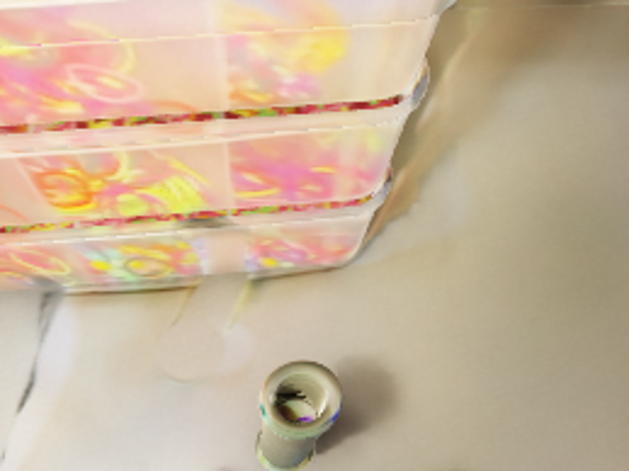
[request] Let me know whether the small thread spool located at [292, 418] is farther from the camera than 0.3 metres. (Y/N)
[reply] N.
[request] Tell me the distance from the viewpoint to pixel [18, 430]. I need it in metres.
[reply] Approximately 0.157 metres.
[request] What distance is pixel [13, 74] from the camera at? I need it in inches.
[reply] Approximately 4.3 inches.
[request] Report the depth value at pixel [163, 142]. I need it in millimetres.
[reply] Approximately 132 millimetres.
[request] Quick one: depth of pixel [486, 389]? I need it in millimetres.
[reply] Approximately 183 millimetres.
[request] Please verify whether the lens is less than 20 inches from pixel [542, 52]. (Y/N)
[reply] Y.
